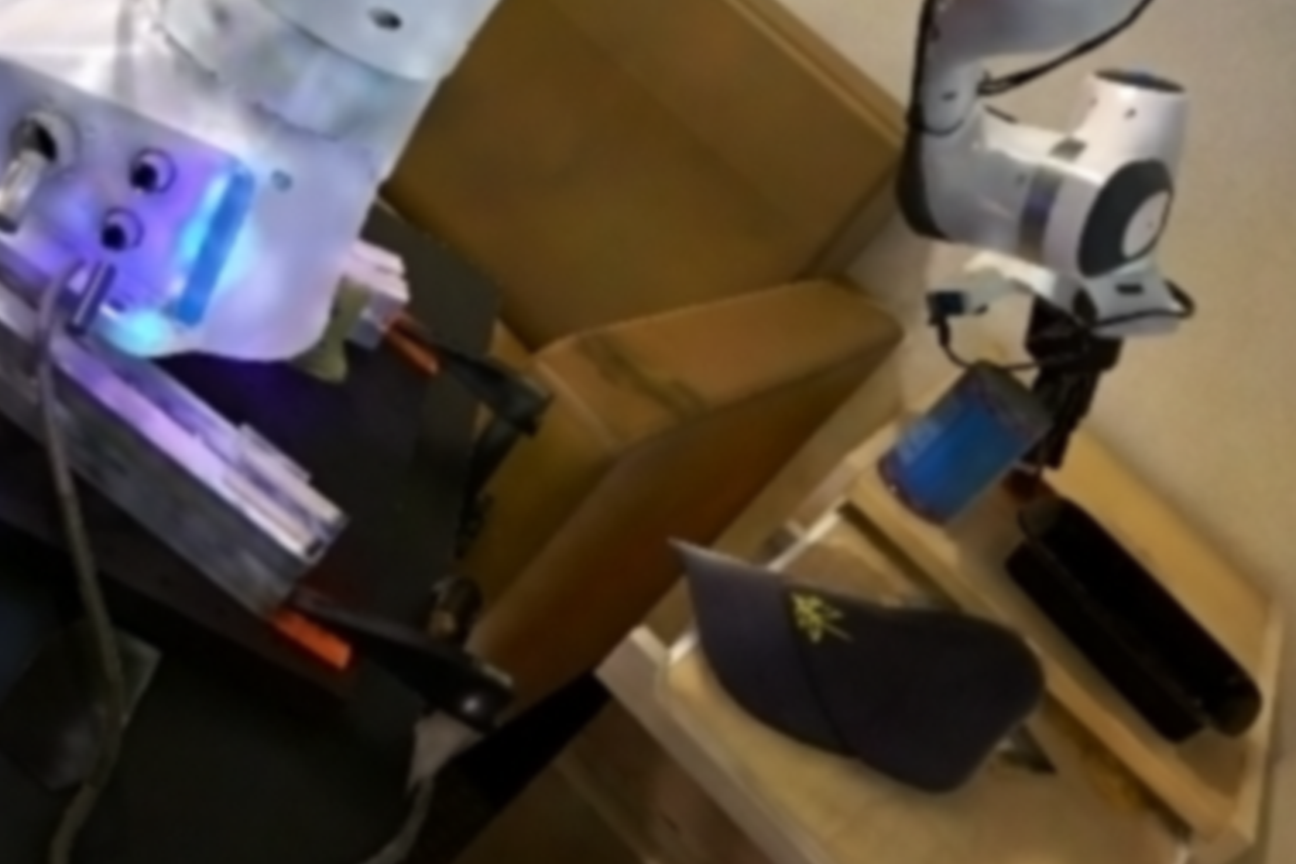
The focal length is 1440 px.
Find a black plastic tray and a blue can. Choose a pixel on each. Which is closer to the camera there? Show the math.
Black plastic tray: at (1098, 591), depth ≈ 120.0 cm
Blue can: at (968, 430), depth ≈ 108.5 cm
Depths: 108.5 < 120.0
Closer to the camera: blue can
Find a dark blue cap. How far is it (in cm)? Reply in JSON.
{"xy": [920, 728], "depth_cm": 89.2}
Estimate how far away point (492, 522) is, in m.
1.092
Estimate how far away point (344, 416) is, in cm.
72.9
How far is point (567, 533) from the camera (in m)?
1.101
